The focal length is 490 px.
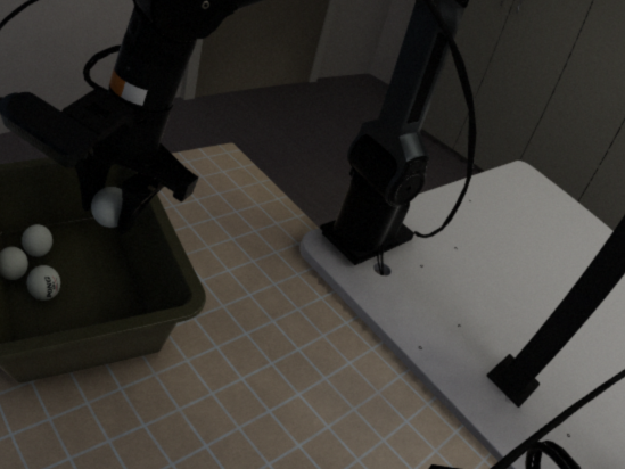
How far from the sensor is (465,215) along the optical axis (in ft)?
2.775

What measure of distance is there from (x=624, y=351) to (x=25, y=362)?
0.829m

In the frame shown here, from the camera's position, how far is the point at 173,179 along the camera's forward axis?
1.309ft

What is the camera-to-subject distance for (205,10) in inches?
12.77

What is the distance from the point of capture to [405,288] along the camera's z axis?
0.661 metres

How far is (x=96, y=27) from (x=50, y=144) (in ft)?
6.813

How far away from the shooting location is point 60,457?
14.96 inches

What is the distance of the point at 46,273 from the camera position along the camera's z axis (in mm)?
484

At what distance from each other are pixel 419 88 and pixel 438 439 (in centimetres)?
39.2

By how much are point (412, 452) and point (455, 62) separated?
396 millimetres

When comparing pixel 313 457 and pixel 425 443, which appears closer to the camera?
pixel 313 457

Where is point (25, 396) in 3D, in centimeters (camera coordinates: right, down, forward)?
(-28.4, 16.2, 41.3)

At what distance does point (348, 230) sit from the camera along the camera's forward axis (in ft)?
2.163

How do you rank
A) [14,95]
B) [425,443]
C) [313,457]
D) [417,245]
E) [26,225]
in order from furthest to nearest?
[417,245] → [26,225] → [425,443] → [313,457] → [14,95]

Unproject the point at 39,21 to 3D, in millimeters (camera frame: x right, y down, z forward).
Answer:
(-1183, -944, 1781)

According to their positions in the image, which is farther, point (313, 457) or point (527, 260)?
point (527, 260)

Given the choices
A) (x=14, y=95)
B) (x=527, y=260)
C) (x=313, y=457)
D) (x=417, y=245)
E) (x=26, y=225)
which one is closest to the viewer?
(x=14, y=95)

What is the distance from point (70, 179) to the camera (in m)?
0.585

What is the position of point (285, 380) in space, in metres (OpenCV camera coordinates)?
(-0.029, 0.159, 0.519)

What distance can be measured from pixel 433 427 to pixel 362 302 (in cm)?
18.4

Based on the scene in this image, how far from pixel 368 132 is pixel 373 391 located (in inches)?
12.34

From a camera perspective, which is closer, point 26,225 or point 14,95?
point 14,95

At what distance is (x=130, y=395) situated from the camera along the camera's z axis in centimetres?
45.3
